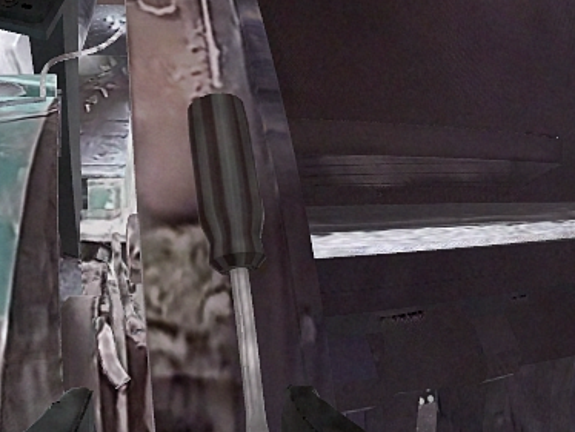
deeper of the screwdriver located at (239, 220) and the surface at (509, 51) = the surface at (509, 51)
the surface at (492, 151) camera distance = 25.7 in
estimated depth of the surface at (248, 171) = 6.2 in
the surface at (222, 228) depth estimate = 5.9 in
